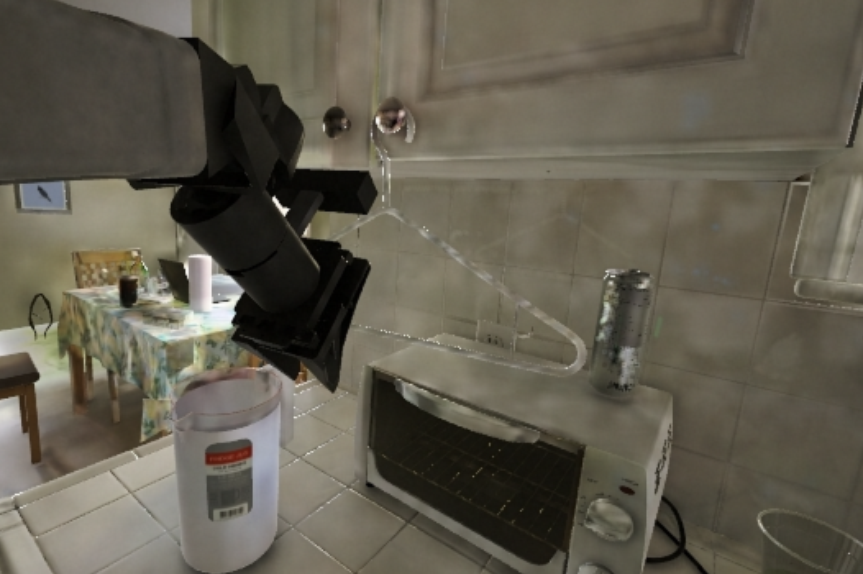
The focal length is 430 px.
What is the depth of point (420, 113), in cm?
44.1
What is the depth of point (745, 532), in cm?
55.9
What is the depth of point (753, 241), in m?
0.522
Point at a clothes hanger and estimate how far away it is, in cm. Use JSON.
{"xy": [442, 348], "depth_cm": 44.2}
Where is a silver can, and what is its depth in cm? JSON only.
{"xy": [637, 294], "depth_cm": 50.8}
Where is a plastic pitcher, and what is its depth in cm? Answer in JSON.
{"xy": [217, 487], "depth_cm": 46.6}
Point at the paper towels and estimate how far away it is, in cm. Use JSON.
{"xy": [197, 268], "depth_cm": 210.8}
